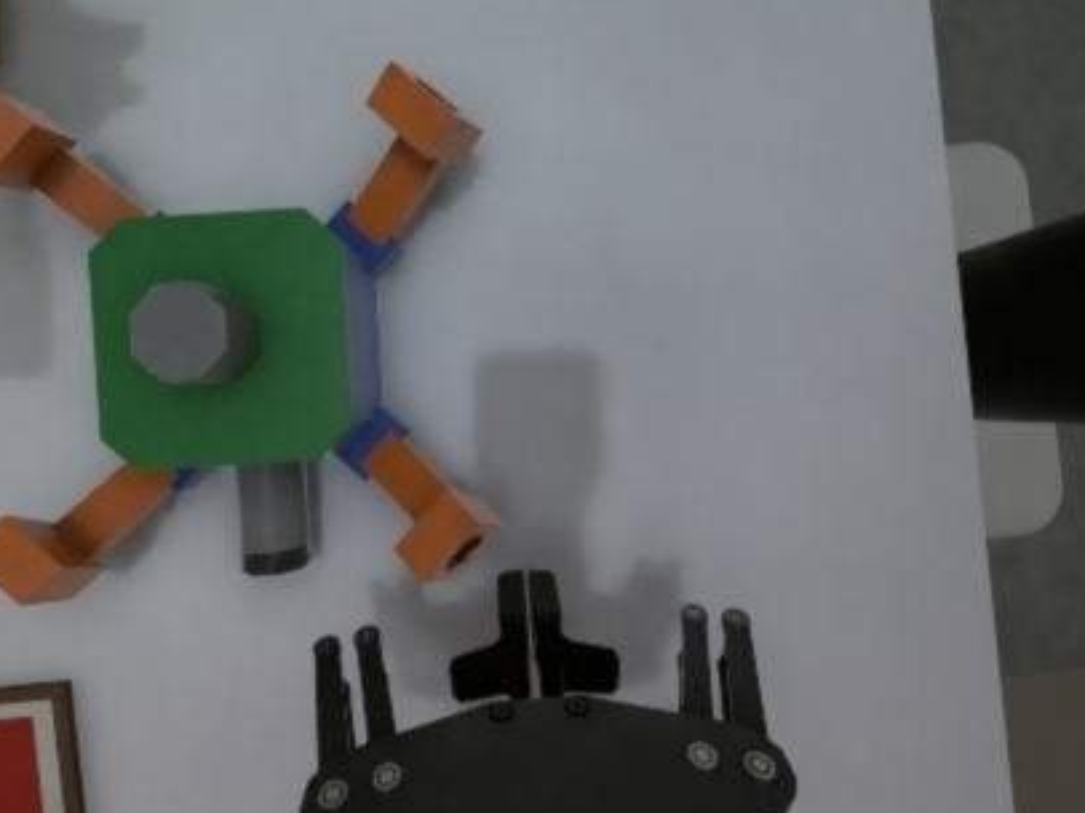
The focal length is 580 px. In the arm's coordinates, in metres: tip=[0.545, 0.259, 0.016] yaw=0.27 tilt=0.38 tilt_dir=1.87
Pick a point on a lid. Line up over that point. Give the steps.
Lid: pixel (273, 373)
Going straight down, the gripper lands at: (522, 548)
Gap right in the image ≈ -0.066 m
Gap up in the image ≈ 0.065 m
Image right, in the arm's axes = (cos(yaw), sin(yaw)) = (cos(0.27), sin(0.27)) = (0.964, 0.267)
Image up, in the arm's axes = (-sin(yaw), cos(yaw)) = (-0.267, 0.964)
Move = gap right × image right + gap up × image up = -0.066 × (0.964, 0.267) + 0.065 × (-0.267, 0.964) = (-0.081, 0.045) m
New position = tip + move = (0.545, 0.259) + (-0.081, 0.045) = (0.464, 0.304) m
Distance to move = √((-0.081)² + 0.045²) = 0.093 m
Lined up before moving (within 0.02 m)? 0.093 ≥ 0.02, so no
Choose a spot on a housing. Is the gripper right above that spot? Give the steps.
Housing: pixel (420, 116)
Going straight down, the gripper lands at: (522, 548)
Gap right in the image ≈ -0.022 m
Gap up in the image ≈ 0.131 m
Image right, in the arm's axes = (cos(yaw), sin(yaw)) = (cos(0.27), sin(0.27)) = (0.964, 0.267)
Image up, in the arm's axes = (-sin(yaw), cos(yaw)) = (-0.267, 0.964)
Move = gap right × image right + gap up × image up = -0.022 × (0.964, 0.267) + 0.131 × (-0.267, 0.964) = (-0.056, 0.120) m
New position = tip + move = (0.545, 0.259) + (-0.056, 0.120) = (0.489, 0.379) m
Distance to move = √((-0.056)² + 0.120²) = 0.132 m
Lined up (within 0.02 m)? 0.132 ≥ 0.02, so no
